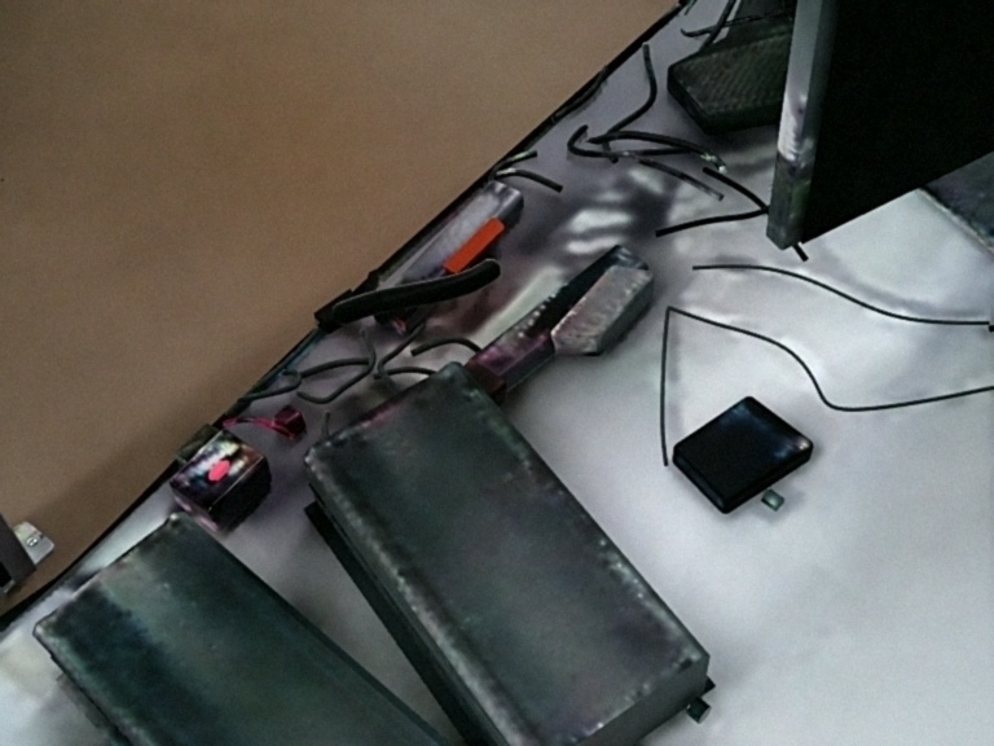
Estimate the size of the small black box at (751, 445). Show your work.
True size ~ 7.2 cm
Edges: (693, 484), (787, 422)
Size in the image = sqrt((787 - 693)**2 + (484 - 422)**2) = 113 px
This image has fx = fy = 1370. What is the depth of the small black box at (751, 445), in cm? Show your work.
Distance from the camera = focal length * true size / size in the image = 1370 * 7.2 / 113 = 87.3 cm
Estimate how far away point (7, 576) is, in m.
0.814
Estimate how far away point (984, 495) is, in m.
0.837
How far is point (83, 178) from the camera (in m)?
1.044
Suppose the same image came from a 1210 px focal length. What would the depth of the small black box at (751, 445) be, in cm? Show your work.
Distance from the camera = focal length * true size / size in the image = 1210 * 7.2 / 113 = 77.1 cm
